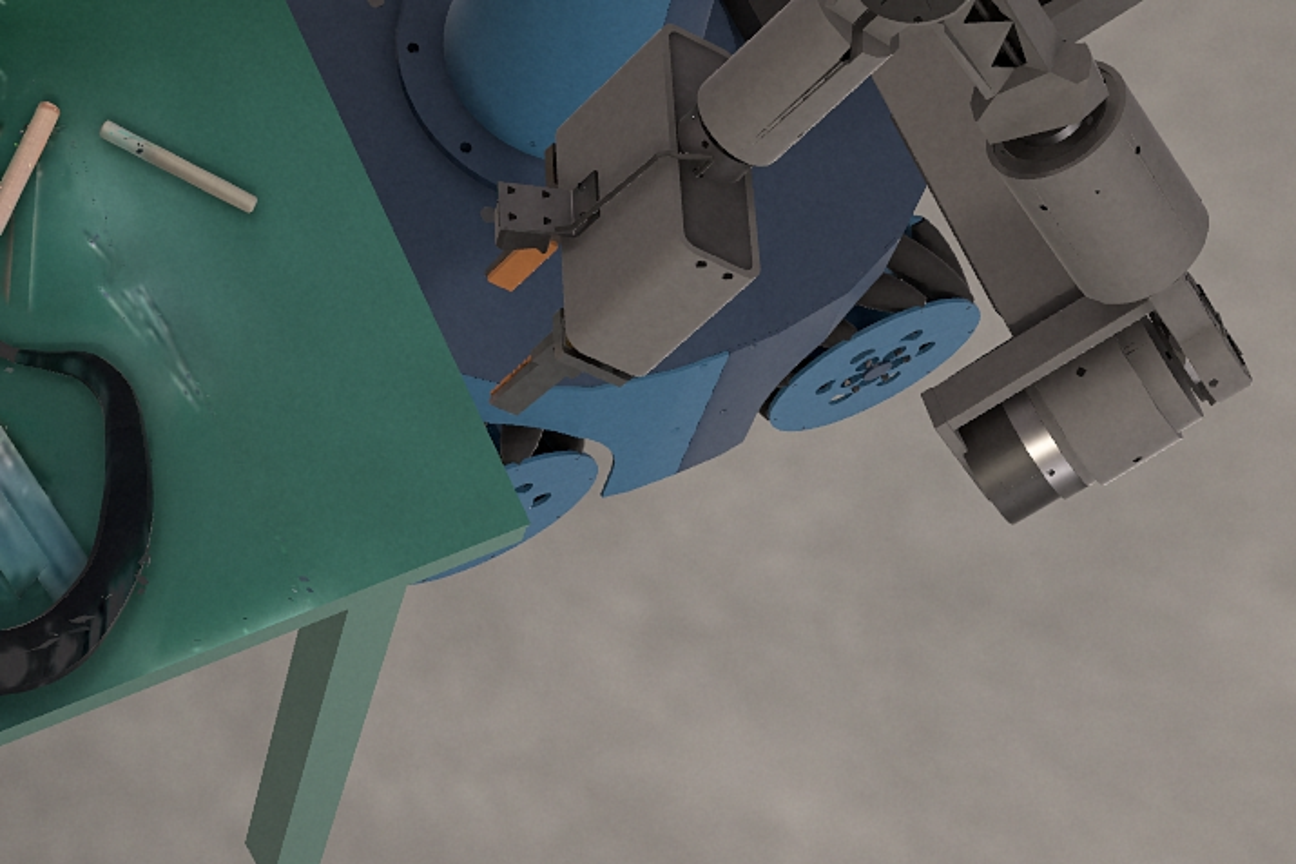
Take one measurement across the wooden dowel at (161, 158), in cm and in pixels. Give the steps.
True size ≈ 9.9 cm
Endpoints: (101, 127), (255, 206)
Apparent size = √((255 - 101)² + (206 - 127)²) = 173 px
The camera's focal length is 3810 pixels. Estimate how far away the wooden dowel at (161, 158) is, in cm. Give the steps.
Depth = focal length × true size / apparent size = 3810 × 9.9 / 173 = 218.0 cm
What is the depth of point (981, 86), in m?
1.706
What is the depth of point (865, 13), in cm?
163.6
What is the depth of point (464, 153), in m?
2.720
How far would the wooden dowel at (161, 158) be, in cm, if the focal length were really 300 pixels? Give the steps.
Depth = focal length × true size / apparent size = 300 × 9.9 / 173 = 17.2 cm
